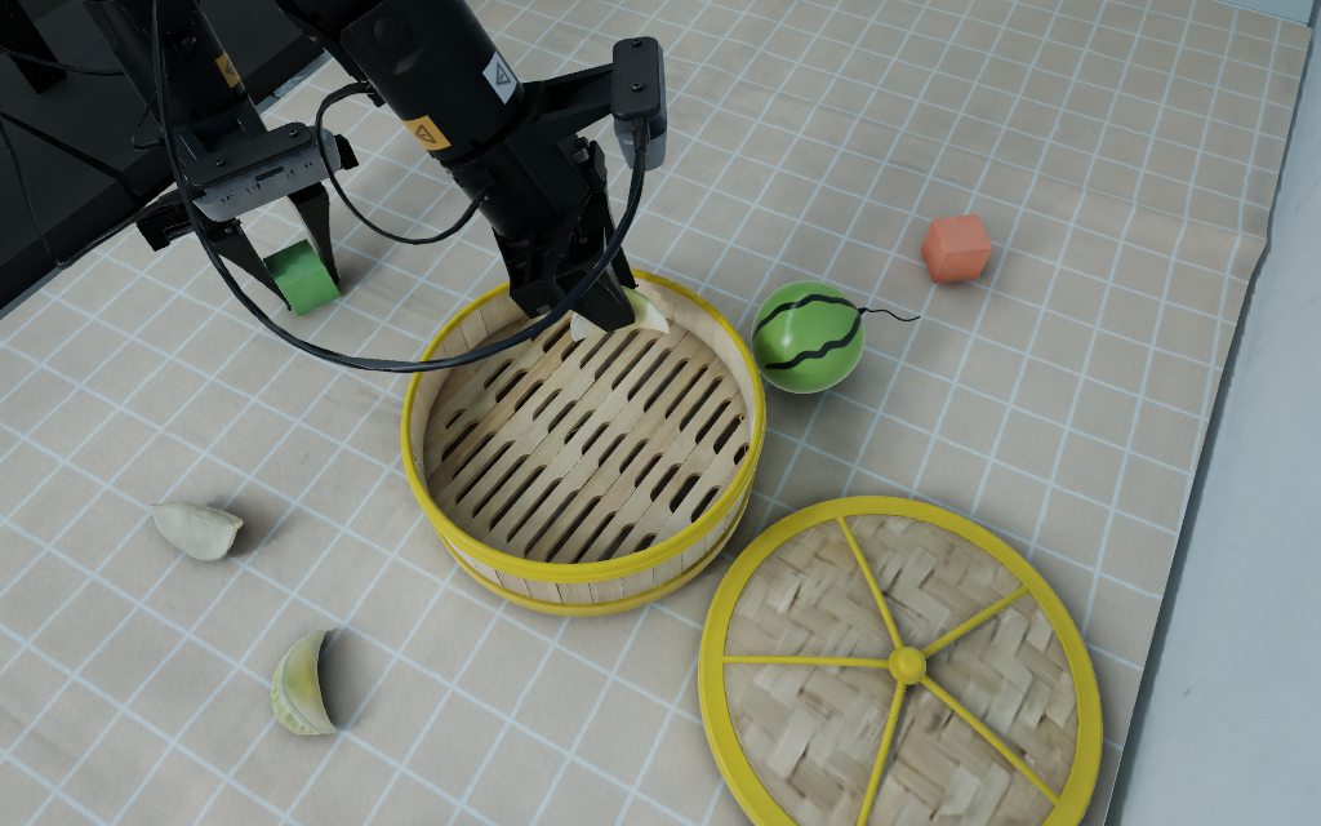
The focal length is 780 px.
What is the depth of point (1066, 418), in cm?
53.4
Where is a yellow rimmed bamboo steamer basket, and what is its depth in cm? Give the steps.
Pixel: (574, 586)
Opposite edges: (437, 534), (760, 378)
Span in the image = √((760 − 437)² + (534 − 378)²) = 359 px
Physical span ≈ 21.3 cm
Distance = focal length × physical span / span in the image = 780 × 21.3 / 359 = 46.3 cm
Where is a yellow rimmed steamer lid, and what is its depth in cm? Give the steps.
Pixel: (960, 727)
Opposite edges: (698, 660), (1091, 660)
Span in the image = 1091 − 698 = 393 px
Physical span ≈ 21.9 cm
Distance = focal length × physical span / span in the image = 780 × 21.9 / 393 = 43.5 cm
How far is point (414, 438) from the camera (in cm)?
47.4
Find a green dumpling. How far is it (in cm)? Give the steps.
Pixel: (298, 682)
Opposite edges: (296, 642), (306, 734)
Span in the image = √((306 − 296)² + (734 − 642)²) = 93 px
Physical span ≈ 4.9 cm
Distance = focal length × physical span / span in the image = 780 × 4.9 / 93 = 41.1 cm
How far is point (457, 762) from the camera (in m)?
0.42
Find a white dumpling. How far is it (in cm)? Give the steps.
Pixel: (174, 518)
Opposite edges: (183, 552), (199, 504)
Span in the image = √((199 − 183)² + (552 − 504)²) = 51 px
Physical span ≈ 3.1 cm
Distance = focal length × physical span / span in the image = 780 × 3.1 / 51 = 47.4 cm
